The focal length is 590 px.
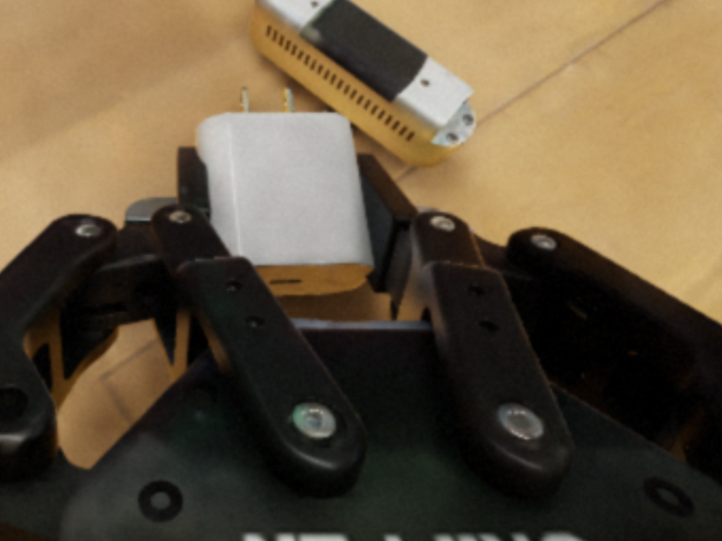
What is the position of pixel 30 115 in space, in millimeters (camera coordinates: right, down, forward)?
(-112, -52, 171)

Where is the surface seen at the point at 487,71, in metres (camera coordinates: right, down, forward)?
(0.041, -0.076, 0.234)

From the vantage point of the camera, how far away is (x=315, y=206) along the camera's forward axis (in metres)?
0.143

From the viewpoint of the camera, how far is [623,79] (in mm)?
251

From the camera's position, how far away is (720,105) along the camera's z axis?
0.854 feet

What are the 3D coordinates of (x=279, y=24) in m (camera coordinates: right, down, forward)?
(-0.029, -0.083, 0.189)

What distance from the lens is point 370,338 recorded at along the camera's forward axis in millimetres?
99

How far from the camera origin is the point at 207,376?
0.083 m

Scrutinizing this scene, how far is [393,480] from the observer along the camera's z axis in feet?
0.256

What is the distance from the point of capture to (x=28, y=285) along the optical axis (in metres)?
0.085

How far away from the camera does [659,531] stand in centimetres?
8.3

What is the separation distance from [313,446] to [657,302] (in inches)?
2.97

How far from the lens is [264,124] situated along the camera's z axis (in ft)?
0.478
